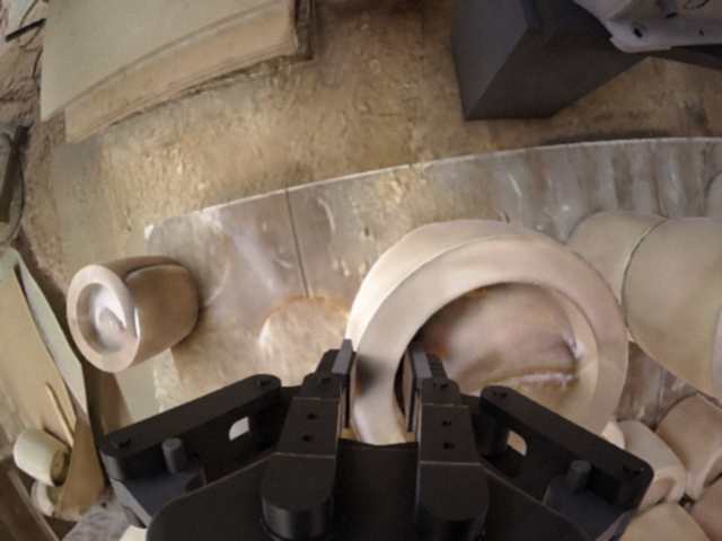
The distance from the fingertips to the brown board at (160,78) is 29.1 cm.
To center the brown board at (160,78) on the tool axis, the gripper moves 18.9 cm to the left and 18.4 cm up.
